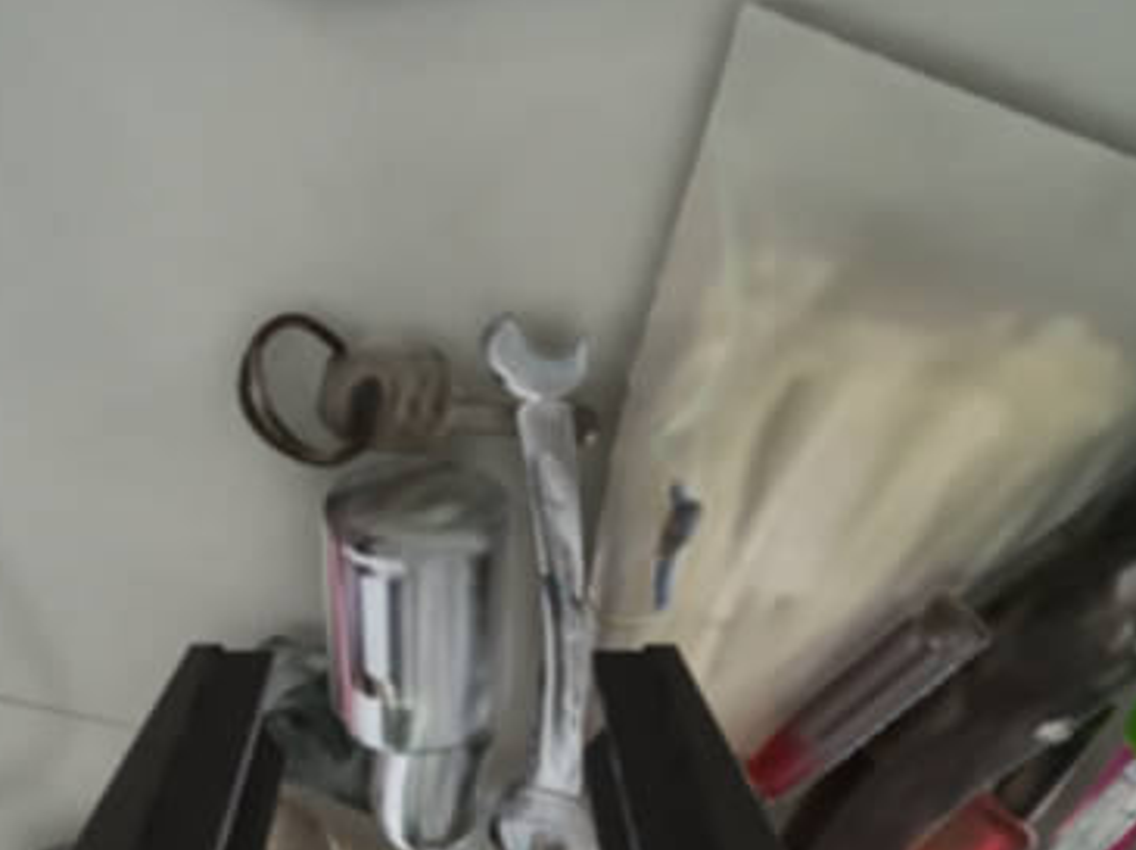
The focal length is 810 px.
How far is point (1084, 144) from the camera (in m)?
0.121
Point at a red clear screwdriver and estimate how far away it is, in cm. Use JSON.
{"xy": [876, 677], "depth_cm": 14.4}
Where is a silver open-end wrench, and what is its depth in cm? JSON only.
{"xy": [502, 353], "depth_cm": 13.6}
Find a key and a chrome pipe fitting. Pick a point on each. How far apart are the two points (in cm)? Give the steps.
Key: pixel (365, 400), depth ≈ 13.9 cm
Chrome pipe fitting: pixel (431, 586), depth ≈ 12.0 cm
Offset across the image ≈ 3.0 cm
Depth offset = 13.9 − 12.0 = 1.9 cm
Distance = √(offset across the image² + depth offset²) = √(3.0² + 1.9²) = 3.6 cm
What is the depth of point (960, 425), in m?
0.132
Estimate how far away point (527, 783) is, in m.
0.162
